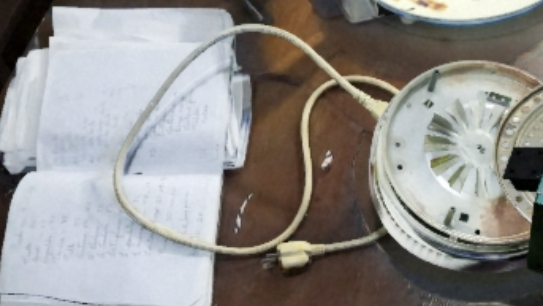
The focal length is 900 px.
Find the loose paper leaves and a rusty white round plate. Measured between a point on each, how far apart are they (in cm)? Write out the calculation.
Loose paper leaves: pixel (29, 91), depth ≈ 108.0 cm
Rusty white round plate: pixel (486, 213), depth ≈ 80.5 cm
Difference in the image plane ≈ 48.0 cm
Depth difference = 108.0 - 80.5 = 27.5 cm
Distance = √(difference in the image plane² + depth difference²) = √(48.0² + 27.5²) = 55.3 cm
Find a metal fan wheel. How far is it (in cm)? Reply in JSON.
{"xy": [466, 145], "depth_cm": 83.4}
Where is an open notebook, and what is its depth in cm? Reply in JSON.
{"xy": [78, 263], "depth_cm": 94.4}
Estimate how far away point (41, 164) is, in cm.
102.6
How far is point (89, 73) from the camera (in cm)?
106.7
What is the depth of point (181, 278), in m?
0.917
